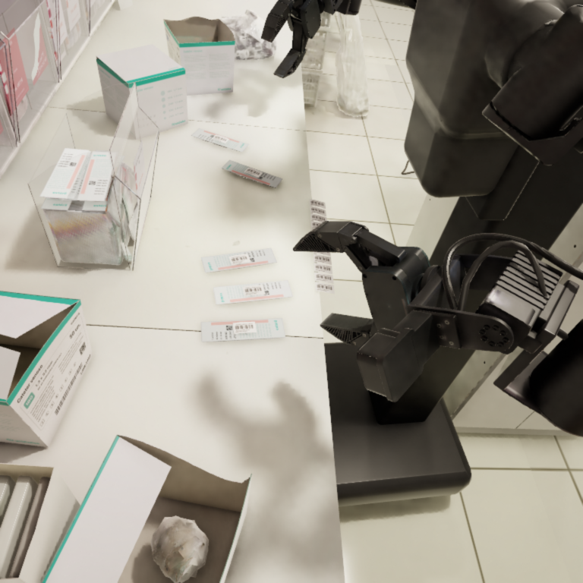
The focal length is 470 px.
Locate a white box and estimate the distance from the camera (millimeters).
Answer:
(199, 55), 1106 millimeters

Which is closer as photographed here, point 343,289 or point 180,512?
point 180,512

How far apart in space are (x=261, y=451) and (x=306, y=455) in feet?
0.187

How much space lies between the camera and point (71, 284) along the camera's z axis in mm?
732

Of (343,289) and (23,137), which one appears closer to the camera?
(23,137)

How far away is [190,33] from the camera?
1.190 metres

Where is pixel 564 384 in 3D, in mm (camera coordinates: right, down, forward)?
(228, 78, 393)

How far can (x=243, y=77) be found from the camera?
4.173 ft

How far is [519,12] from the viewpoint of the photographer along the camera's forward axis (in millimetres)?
570

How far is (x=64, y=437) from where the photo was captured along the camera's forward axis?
1.882ft

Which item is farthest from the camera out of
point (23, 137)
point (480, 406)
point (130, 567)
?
point (480, 406)

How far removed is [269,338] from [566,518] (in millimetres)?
1599

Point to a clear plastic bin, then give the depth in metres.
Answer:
(104,225), 0.689 metres

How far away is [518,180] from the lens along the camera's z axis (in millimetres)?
831

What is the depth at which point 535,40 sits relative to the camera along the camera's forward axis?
1.767 ft

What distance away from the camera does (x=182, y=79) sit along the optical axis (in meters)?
0.998

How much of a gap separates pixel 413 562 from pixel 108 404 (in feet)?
4.398

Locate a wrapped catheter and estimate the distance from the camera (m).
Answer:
[266, 330], 0.707 m

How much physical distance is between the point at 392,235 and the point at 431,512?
1462mm

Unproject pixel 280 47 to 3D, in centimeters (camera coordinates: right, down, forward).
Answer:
(-3.4, -74.5, 143.4)
